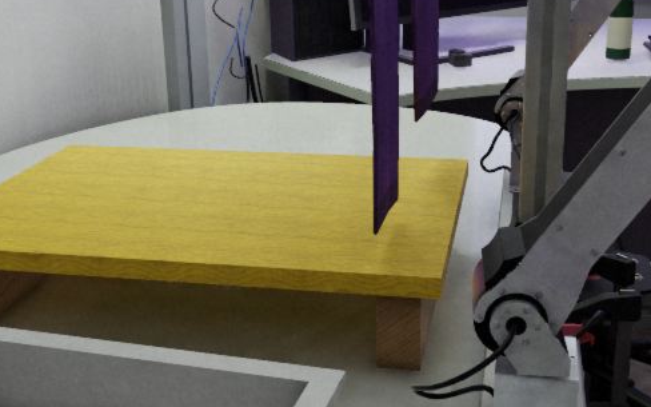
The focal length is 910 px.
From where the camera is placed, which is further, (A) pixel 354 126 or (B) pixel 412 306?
(A) pixel 354 126

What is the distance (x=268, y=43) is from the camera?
96.52 inches

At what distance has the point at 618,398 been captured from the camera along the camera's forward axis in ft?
2.73

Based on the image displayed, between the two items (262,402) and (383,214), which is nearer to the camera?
(262,402)

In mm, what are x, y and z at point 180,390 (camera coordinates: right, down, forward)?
(-112, 145, 709)

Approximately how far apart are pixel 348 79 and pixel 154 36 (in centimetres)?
50.6

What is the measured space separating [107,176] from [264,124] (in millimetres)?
665

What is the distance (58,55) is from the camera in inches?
66.42

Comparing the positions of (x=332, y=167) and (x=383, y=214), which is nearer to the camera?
(x=383, y=214)

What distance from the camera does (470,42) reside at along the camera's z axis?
263.0cm

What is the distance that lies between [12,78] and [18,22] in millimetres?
99

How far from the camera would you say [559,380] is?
626 millimetres

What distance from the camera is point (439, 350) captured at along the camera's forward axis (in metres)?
0.87

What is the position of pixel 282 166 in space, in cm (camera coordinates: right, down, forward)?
(-5.2, -4.5, 109.6)

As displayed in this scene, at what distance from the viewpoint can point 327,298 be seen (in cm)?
98.2

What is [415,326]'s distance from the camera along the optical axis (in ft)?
2.67

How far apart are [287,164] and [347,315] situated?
239mm
